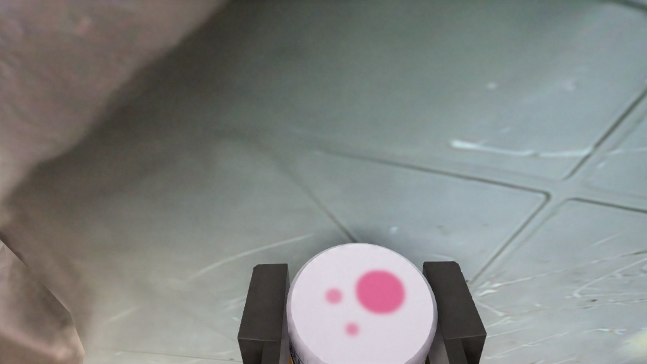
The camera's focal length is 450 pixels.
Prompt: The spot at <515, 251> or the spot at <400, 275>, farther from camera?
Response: spot at <515, 251>

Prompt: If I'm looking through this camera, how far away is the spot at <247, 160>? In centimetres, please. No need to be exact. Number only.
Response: 9

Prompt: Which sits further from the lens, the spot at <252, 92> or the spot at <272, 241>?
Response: spot at <272, 241>

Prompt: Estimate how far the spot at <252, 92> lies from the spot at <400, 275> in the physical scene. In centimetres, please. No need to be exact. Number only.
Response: 4

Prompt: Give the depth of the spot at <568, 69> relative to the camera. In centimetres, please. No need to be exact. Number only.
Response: 8

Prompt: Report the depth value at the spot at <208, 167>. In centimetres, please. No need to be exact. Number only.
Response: 9

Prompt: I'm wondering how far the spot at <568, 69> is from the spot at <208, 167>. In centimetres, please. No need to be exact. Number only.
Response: 7

